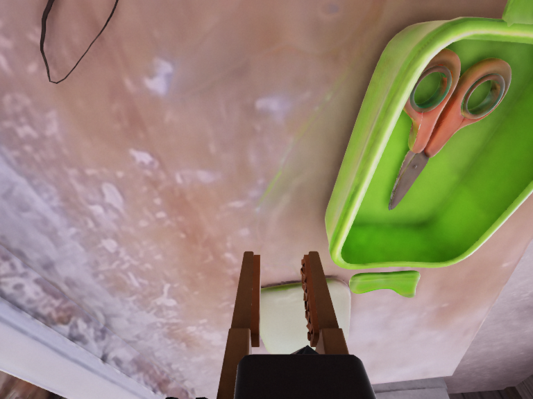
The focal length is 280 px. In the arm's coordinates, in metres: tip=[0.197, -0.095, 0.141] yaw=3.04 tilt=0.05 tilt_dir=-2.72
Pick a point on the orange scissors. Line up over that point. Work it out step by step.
Orange scissors: at (453, 98)
Going straight down, the gripper lands at: (270, 152)
Gap right in the picture: about 0.111 m
Gap up in the picture: about 0.041 m
Picture right, in the arm's axes = (cos(yaw), sin(yaw)) = (cos(3.04), sin(3.04)) = (-0.995, 0.101)
Picture up, in the arm's axes = (-sin(yaw), cos(yaw)) = (-0.101, -0.995)
Move = gap right * picture right + gap up * picture up = 0.111 * (-0.995, 0.101) + 0.041 * (-0.101, -0.995) = (-0.115, -0.030) m
Target = tip + move = (0.197, -0.095) + (-0.115, -0.030) = (0.082, -0.125) m
Distance to move = sqrt((-0.115)^2 + (-0.030)^2) = 0.119 m
Lined up before moving (within 0.02 m)? 0.119 >= 0.02, so no
